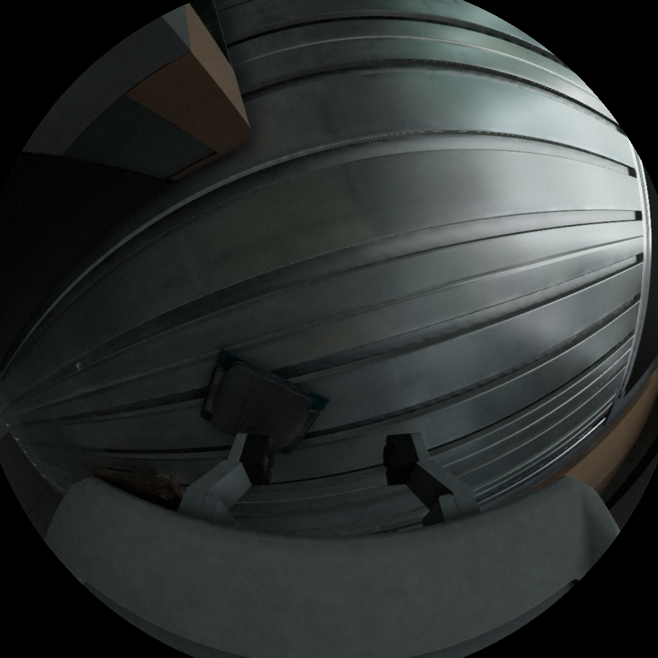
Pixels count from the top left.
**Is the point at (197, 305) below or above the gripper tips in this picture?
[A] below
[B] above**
[B] above

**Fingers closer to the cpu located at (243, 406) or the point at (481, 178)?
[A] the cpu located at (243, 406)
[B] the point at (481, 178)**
[A] the cpu located at (243, 406)

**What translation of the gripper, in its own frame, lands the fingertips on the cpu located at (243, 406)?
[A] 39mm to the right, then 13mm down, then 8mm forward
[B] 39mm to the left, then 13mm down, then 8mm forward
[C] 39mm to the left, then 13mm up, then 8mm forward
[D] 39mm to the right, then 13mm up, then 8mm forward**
[C] 39mm to the left, then 13mm up, then 8mm forward

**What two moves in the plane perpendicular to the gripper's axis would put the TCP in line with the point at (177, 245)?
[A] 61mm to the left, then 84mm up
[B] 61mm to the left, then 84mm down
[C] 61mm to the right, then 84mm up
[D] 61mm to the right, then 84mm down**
[A] 61mm to the left, then 84mm up

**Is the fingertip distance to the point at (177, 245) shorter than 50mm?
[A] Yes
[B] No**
[B] No

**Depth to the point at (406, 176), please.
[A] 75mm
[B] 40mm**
[A] 75mm

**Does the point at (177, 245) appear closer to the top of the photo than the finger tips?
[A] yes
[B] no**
[A] yes

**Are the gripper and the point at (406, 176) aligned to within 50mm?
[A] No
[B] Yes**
[A] No

